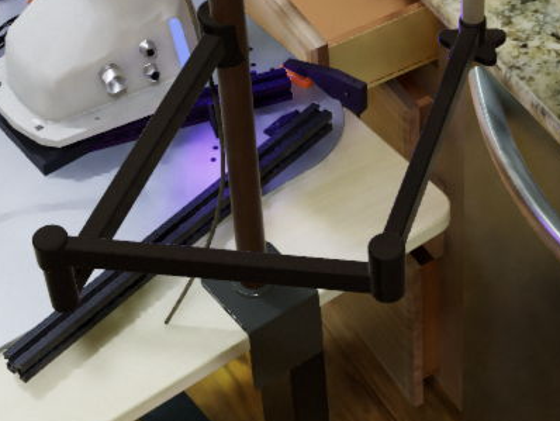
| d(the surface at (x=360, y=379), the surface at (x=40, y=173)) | 106 centimeters. |
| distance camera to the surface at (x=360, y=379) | 262 centimeters. |
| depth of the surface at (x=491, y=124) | 185 centimeters. |
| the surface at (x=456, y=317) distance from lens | 231 centimeters. |
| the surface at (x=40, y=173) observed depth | 167 centimeters. |
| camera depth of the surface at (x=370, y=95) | 211 centimeters. |
